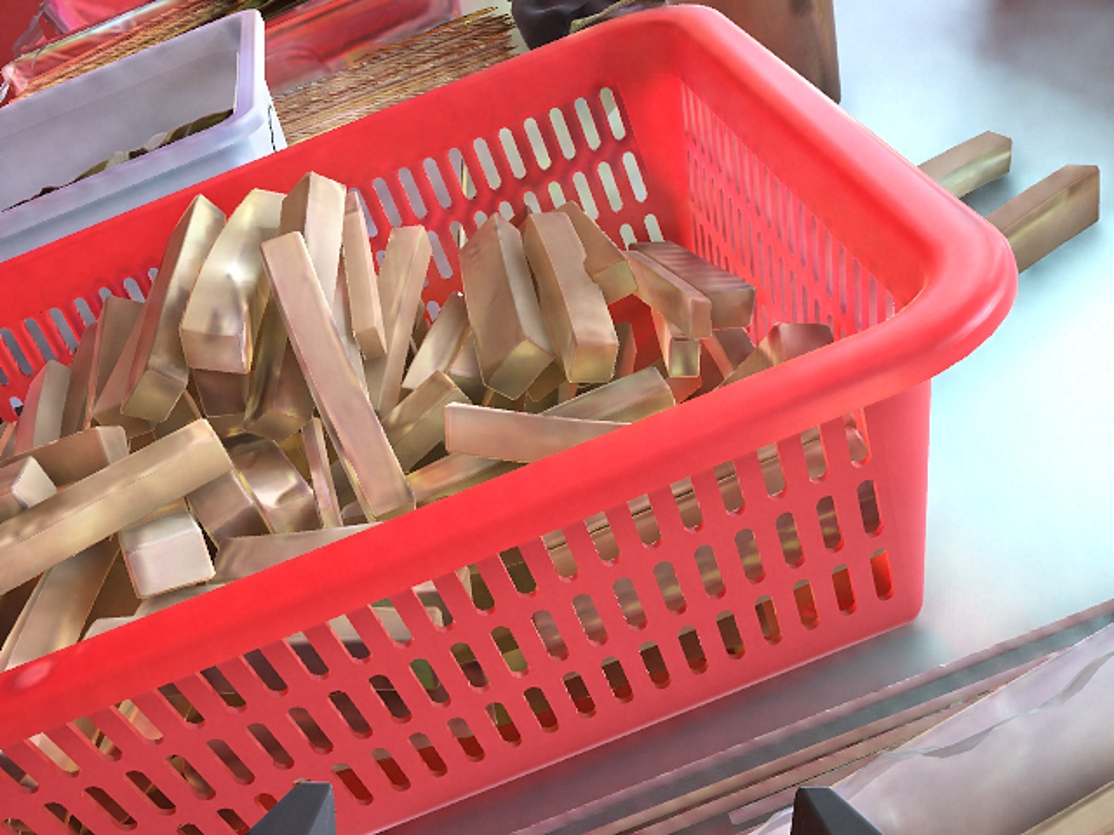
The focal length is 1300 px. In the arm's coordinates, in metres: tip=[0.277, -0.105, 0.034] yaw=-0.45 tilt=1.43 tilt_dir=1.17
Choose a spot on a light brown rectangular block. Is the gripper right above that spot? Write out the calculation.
Light brown rectangular block: at (681, 298)
Going straight down, the gripper lands: below the image
Offset right in the image ≈ 0.007 m
Offset up in the image ≈ 0.293 m
Image right, in the arm's axes = (cos(yaw), sin(yaw)) = (cos(-0.45), sin(-0.45)) = (0.900, -0.435)
Image up, in the arm's axes = (-sin(yaw), cos(yaw)) = (0.435, 0.900)
Move = offset right × image right + offset up × image up = 0.007 × (0.900, -0.435) + 0.293 × (0.435, 0.900) = (0.134, 0.261) m
New position = tip + move = (0.277, -0.105) + (0.134, 0.261) = (0.411, 0.156) m
Distance to move = √(0.134² + 0.261²) = 0.293 m
Lined up (within 0.02 m)? 0.293 ≥ 0.02, so no
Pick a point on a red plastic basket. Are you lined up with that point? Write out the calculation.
Red plastic basket: at (942, 289)
Going straight down, the gripper lands: below the image
Offset right in the image ≈ 0.066 m
Offset up in the image ≈ 0.160 m
Image right, in the arm's axes = (cos(yaw), sin(yaw)) = (cos(-0.45), sin(-0.45)) = (0.900, -0.435)
Image up, in the arm's axes = (-sin(yaw), cos(yaw)) = (0.435, 0.900)
Move = offset right × image right + offset up × image up = 0.066 × (0.900, -0.435) + 0.160 × (0.435, 0.900) = (0.129, 0.115) m
New position = tip + move = (0.277, -0.105) + (0.129, 0.115) = (0.406, 0.010) m
Distance to move = √(0.129² + 0.115²) = 0.173 m
Lined up (within 0.02 m)? 0.173 ≥ 0.02, so no
